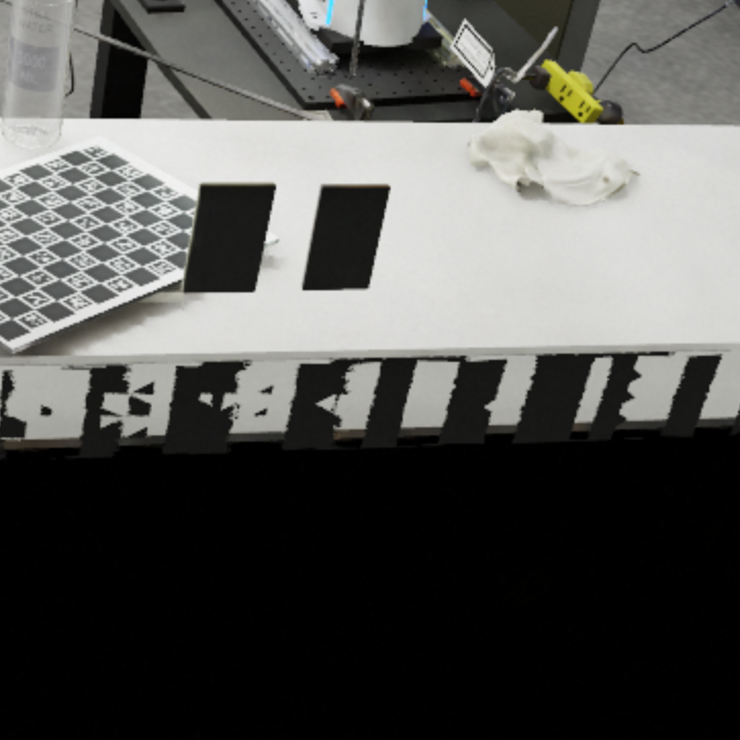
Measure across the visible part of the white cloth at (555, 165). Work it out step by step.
Real span ~ 17.1 cm
Edges: (488, 128), (611, 197)
Span in the image = sqrt((611 - 488)**2 + (197 - 128)**2) = 141 px
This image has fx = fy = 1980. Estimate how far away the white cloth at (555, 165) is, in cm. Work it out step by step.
Distance from the camera = focal length * real span / span in the image = 1980 * 17.1 / 141 = 240.1 cm
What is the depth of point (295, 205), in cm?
230.6
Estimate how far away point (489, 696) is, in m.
2.52
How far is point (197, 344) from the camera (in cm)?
205.2
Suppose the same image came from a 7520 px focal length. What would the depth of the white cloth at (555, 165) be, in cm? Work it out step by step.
Distance from the camera = focal length * real span / span in the image = 7520 * 17.1 / 141 = 912.0 cm
